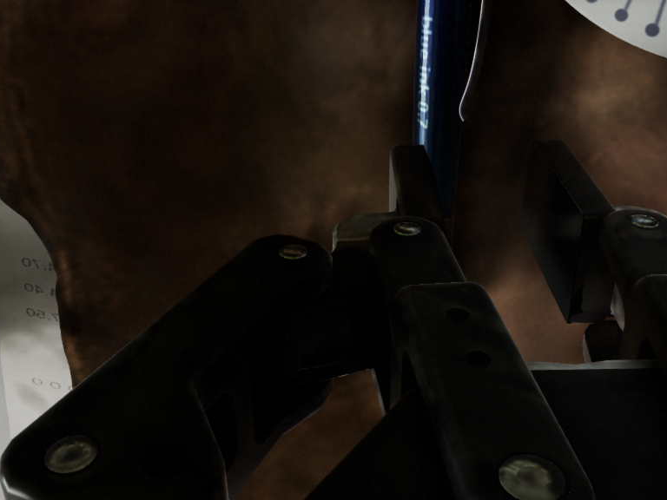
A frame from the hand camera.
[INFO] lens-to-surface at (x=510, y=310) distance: 207 mm
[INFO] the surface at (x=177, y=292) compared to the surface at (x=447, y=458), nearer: the surface at (x=447, y=458)
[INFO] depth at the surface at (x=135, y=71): 181 mm
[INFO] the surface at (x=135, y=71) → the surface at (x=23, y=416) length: 166 mm
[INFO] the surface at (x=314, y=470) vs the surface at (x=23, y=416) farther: the surface at (x=23, y=416)
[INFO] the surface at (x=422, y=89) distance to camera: 178 mm
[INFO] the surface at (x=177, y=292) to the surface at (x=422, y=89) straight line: 79 mm
